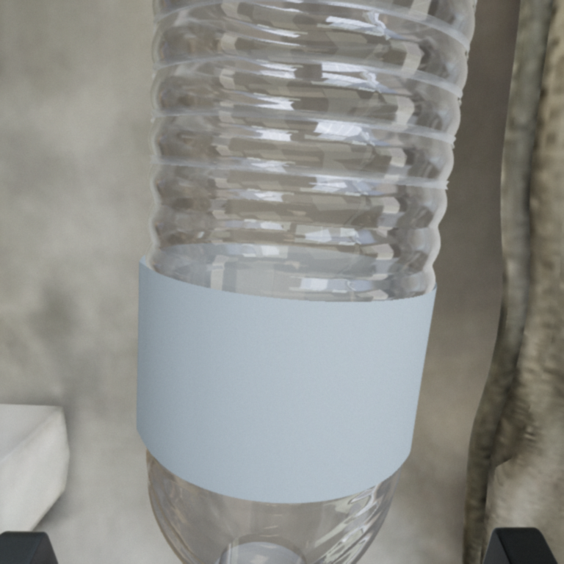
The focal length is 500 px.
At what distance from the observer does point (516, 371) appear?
0.318ft

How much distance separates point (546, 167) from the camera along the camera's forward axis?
80mm

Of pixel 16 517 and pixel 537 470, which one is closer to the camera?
pixel 537 470

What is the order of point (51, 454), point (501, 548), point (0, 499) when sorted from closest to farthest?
1. point (501, 548)
2. point (0, 499)
3. point (51, 454)

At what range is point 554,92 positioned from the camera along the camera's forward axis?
7.7cm

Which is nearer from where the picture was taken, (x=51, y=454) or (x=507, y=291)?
(x=507, y=291)

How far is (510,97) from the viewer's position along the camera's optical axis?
8.2 cm

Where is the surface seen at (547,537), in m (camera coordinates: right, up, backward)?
(0.059, -0.057, -0.111)

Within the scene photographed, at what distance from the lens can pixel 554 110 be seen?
0.253 feet

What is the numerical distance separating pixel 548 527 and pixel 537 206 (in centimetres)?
7.3

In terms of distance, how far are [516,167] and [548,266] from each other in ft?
0.058

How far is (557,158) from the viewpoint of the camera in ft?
0.257

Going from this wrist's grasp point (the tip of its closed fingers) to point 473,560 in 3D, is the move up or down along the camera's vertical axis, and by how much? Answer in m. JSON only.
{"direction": "down", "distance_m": 0.027}

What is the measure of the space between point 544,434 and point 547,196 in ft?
0.156

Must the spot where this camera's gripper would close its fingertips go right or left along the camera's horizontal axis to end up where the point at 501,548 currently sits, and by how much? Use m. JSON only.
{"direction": "right", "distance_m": 0.036}

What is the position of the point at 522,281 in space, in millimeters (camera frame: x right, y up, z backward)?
(43, 0, -89)

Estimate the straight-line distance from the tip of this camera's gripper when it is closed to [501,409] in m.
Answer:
0.052

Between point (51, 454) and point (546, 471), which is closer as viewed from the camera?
point (546, 471)

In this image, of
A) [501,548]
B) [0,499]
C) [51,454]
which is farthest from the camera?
[51,454]

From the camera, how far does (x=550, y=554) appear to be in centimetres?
7.5

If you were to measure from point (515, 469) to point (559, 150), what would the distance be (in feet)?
0.222

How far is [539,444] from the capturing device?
9.9cm

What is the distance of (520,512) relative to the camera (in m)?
0.111

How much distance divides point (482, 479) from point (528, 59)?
89mm

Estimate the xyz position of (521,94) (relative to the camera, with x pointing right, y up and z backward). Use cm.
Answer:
(3.9, 3.0, -8.0)

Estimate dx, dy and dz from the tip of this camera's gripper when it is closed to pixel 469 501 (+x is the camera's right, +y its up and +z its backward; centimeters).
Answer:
(4.7, -0.8, -2.7)

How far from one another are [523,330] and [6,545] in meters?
0.095
